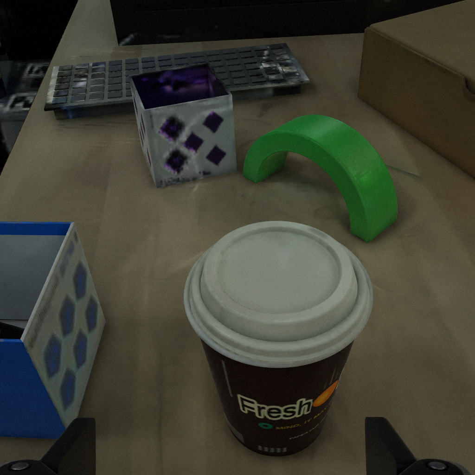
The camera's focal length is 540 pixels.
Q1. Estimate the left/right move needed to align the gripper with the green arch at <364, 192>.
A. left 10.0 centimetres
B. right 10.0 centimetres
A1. B

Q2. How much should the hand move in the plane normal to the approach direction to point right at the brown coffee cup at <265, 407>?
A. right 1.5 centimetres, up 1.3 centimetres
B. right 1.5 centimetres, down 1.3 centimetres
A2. B

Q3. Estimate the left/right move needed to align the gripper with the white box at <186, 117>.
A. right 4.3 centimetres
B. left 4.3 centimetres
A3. B

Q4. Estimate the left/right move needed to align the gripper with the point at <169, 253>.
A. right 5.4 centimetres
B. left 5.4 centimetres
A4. B

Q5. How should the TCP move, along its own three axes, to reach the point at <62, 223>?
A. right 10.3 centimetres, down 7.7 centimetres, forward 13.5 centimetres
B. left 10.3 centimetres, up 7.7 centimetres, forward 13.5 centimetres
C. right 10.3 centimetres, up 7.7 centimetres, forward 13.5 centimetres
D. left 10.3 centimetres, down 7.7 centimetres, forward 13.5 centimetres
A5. B

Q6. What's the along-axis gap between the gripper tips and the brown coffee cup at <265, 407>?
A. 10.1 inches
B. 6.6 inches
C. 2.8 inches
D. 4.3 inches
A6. C

